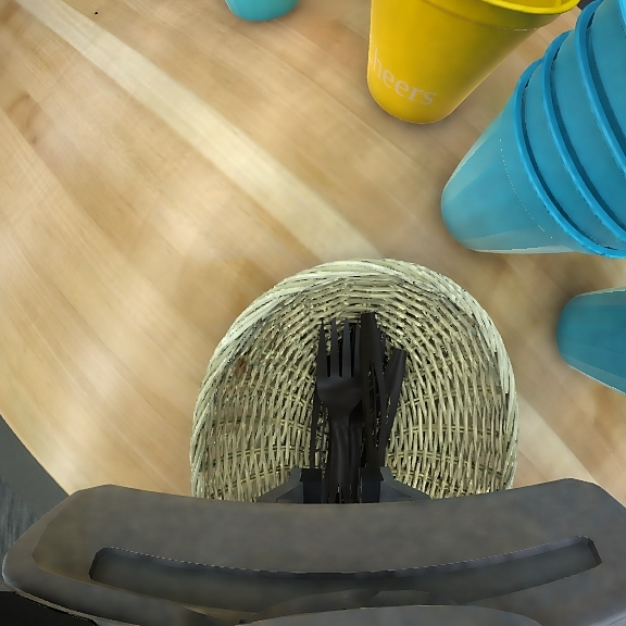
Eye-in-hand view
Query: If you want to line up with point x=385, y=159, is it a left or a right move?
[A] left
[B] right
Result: B
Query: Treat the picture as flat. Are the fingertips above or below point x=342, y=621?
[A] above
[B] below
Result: A
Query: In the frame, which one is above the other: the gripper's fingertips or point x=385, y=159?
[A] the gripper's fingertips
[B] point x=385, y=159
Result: B
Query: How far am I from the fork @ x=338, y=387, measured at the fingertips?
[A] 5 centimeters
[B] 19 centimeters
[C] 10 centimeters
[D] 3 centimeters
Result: A
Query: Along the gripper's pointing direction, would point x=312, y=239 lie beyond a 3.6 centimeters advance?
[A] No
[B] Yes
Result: B
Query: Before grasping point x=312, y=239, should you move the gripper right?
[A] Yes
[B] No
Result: B
